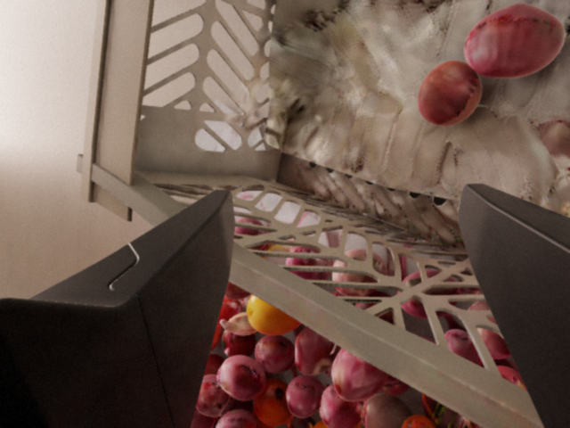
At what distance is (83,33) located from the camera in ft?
2.25

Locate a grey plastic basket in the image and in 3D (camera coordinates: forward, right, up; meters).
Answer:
(154, 156), at (0.322, -0.095, 0.042)

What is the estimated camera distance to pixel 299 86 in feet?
1.26

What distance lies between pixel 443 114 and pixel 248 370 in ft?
0.92

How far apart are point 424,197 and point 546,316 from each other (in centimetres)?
28.0

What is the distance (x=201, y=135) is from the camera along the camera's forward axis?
0.51 meters

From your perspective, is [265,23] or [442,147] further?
[265,23]

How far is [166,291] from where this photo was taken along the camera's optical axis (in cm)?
6.8

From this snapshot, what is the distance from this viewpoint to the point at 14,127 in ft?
2.86

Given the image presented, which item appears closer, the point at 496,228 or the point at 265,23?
the point at 496,228

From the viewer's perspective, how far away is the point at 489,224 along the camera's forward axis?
90 mm

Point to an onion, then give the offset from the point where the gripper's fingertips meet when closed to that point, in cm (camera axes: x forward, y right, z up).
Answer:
[451, 100], offset (18.1, 9.4, 7.3)

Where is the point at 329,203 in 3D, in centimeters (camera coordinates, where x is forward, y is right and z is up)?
(39.2, 4.0, 0.9)

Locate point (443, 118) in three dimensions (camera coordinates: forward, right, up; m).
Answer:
(0.299, 0.108, 0.065)

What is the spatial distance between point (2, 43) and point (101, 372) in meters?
1.07

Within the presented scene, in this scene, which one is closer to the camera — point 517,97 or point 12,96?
point 517,97

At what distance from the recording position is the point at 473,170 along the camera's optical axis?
12.51 inches

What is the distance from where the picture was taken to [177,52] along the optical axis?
0.54m
